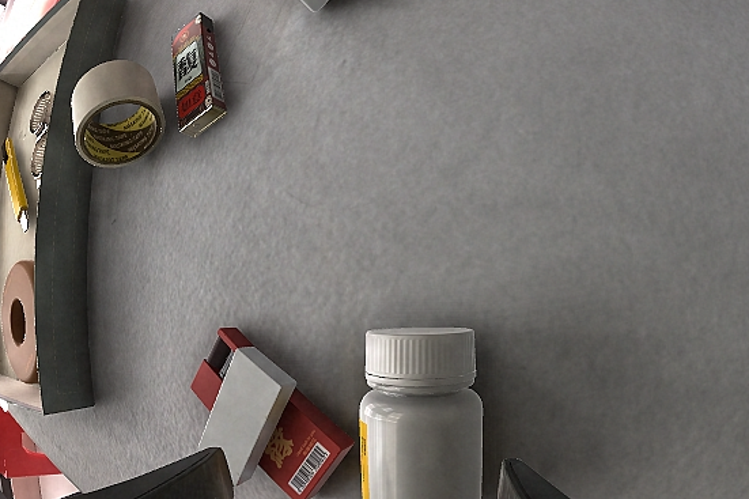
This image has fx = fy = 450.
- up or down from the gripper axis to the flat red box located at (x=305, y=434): down
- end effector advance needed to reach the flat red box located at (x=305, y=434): 6 centimeters
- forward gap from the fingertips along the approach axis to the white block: 5 centimeters
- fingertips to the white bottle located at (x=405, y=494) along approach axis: 2 centimeters
